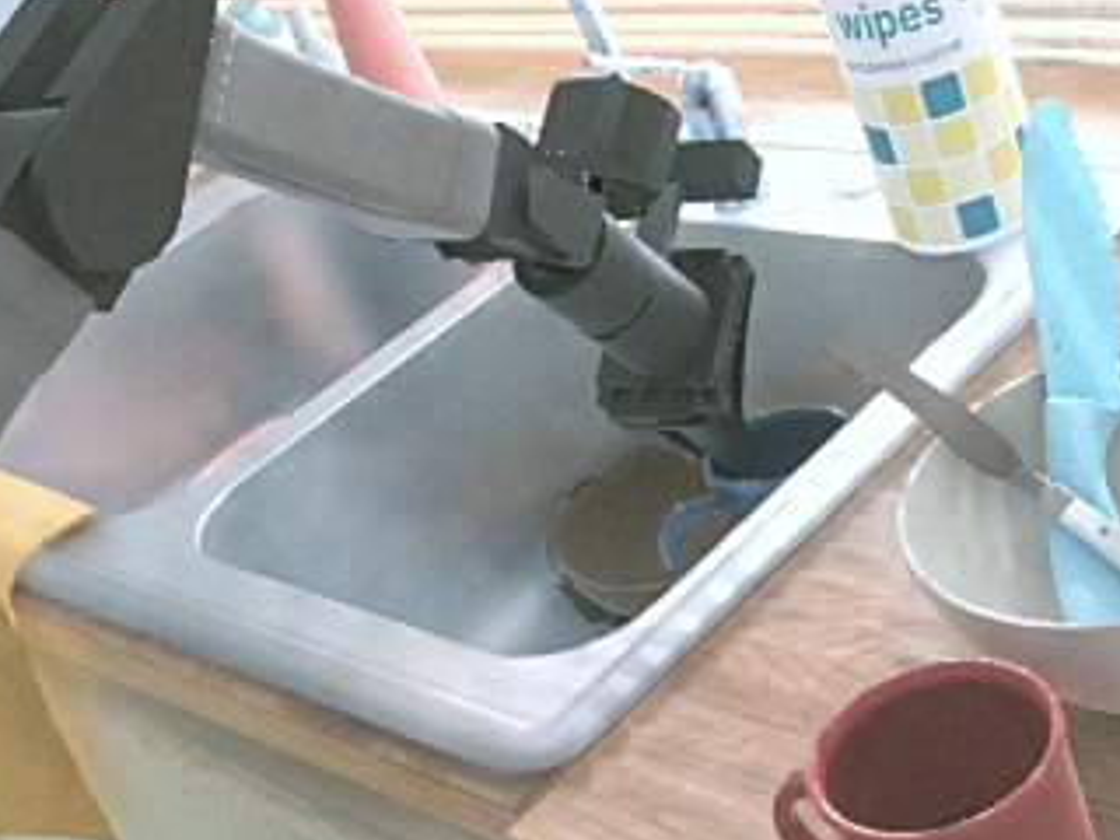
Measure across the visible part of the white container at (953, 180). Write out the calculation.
Physical span ≈ 9.1 cm
Edges: (843, 73), (1000, 21)
Span in the image = √((1000 − 843)² + (73 − 21)²) = 165 px
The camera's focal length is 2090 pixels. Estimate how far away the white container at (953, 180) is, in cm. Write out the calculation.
Depth = focal length × physical span / span in the image = 2090 × 9.1 / 165 = 115.3 cm
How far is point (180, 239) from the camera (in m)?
1.604
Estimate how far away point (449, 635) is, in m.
1.334
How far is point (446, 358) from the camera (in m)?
1.319
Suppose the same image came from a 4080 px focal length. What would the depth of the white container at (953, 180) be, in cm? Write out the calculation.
Depth = focal length × physical span / span in the image = 4080 × 9.1 / 165 = 225.0 cm
